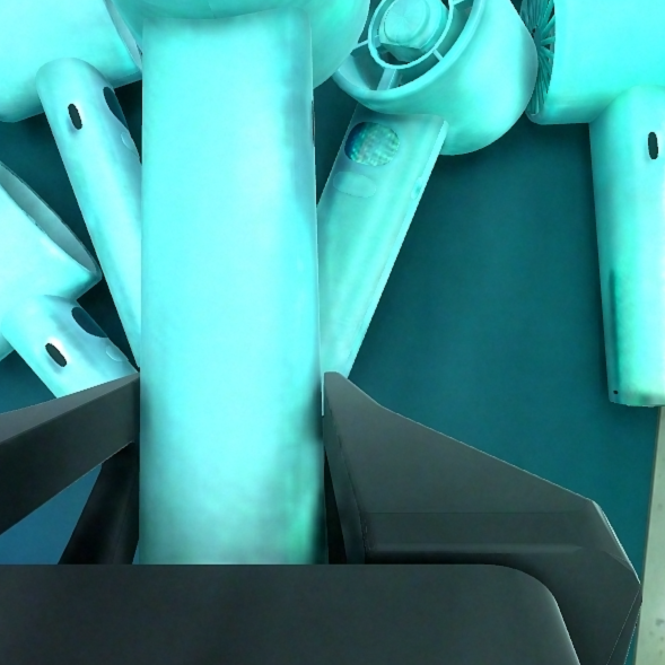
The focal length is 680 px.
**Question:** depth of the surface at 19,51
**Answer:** 8.4 inches

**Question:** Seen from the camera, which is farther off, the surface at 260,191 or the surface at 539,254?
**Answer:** the surface at 539,254

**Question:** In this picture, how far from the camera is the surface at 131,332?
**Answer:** 8.5 inches

